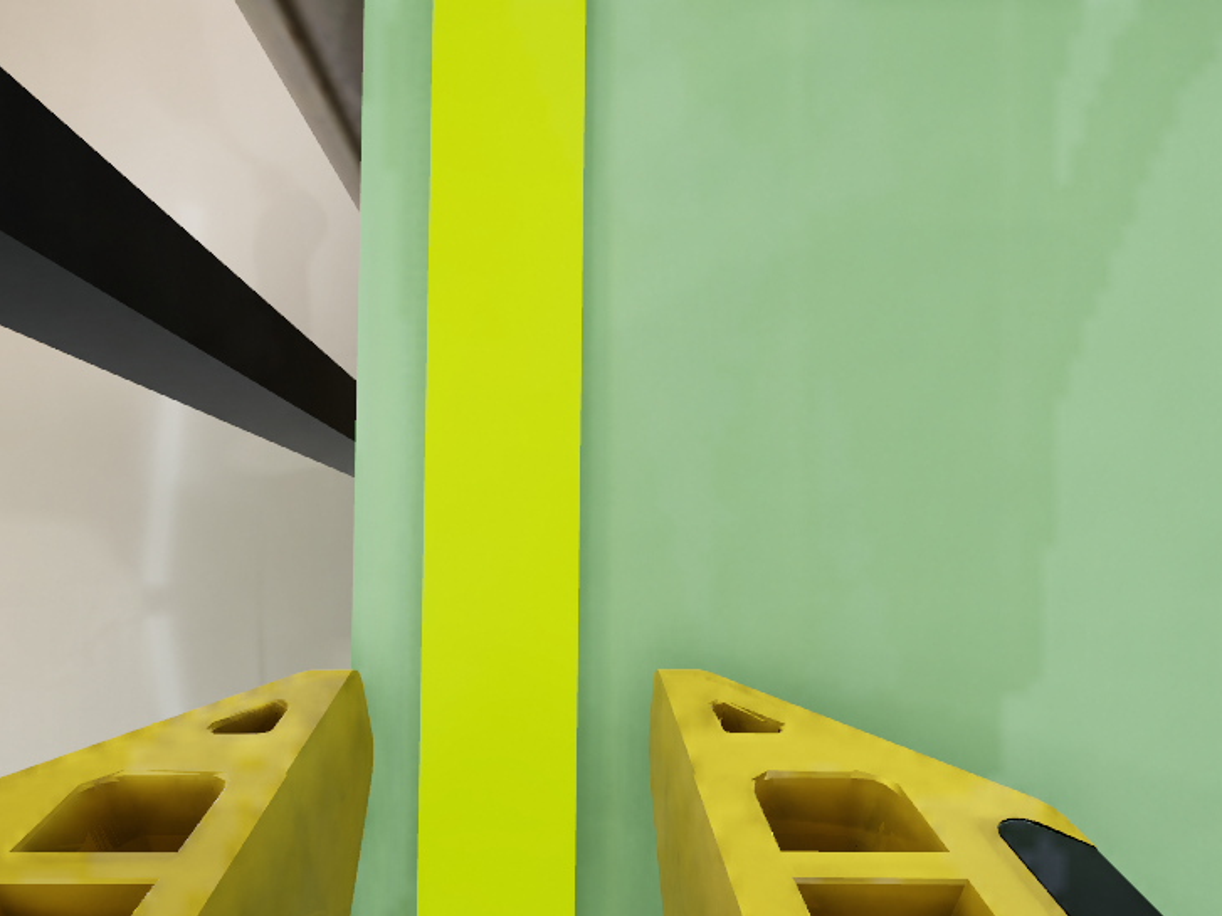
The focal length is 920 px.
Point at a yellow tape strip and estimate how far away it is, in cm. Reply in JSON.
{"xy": [505, 800], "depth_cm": 10.7}
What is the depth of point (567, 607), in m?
0.108
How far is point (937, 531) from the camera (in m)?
0.109
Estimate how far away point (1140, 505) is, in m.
0.109
